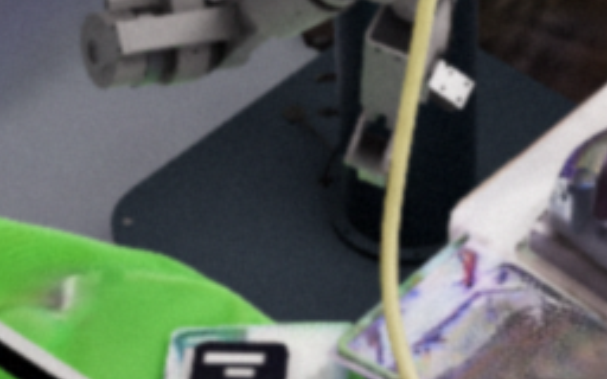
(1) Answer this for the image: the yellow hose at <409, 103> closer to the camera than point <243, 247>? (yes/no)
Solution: yes
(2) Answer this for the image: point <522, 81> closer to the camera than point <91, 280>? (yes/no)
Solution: no
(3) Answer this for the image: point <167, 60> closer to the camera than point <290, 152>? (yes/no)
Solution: yes
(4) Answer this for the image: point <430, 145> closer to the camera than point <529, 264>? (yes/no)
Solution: no
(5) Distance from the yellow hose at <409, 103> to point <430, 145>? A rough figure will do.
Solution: 1.0 meters
